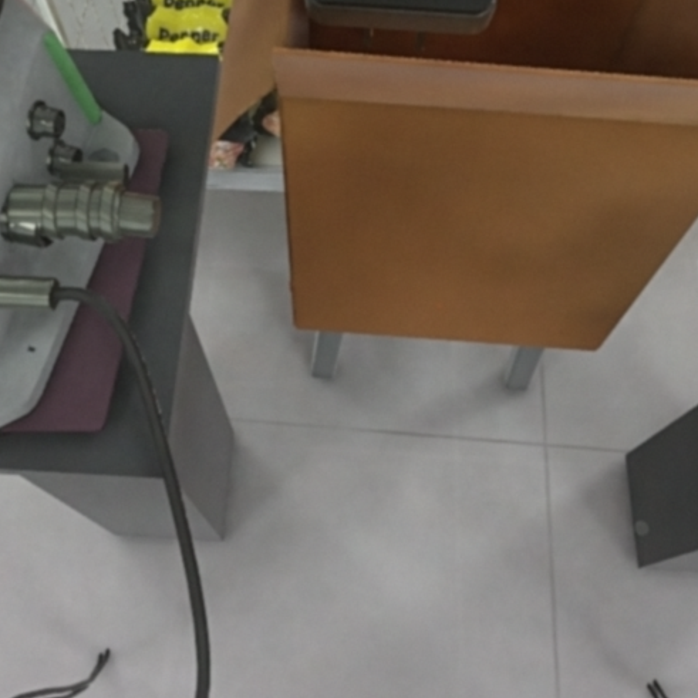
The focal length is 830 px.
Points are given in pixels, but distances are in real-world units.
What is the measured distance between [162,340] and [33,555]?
0.722 m

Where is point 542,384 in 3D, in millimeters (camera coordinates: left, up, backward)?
(-246, -40, -1110)

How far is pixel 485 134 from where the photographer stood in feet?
1.770

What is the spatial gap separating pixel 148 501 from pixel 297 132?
38.5cm

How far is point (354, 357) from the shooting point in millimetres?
1109

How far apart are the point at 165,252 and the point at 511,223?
1.057 ft

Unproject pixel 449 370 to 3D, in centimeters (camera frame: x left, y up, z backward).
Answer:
(-12.9, -2.2, -111.0)

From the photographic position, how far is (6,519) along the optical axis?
102.2 centimetres

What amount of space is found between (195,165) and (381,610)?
713 mm

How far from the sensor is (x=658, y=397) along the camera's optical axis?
1112 millimetres

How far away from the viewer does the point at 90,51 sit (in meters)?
0.449

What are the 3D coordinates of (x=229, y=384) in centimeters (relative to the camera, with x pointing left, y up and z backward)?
(15.7, -4.1, -108.9)

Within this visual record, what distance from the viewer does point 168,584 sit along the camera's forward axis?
1008 millimetres

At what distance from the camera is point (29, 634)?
983 millimetres

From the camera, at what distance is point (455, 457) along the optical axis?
107.4cm

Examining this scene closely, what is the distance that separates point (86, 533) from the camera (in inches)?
40.21
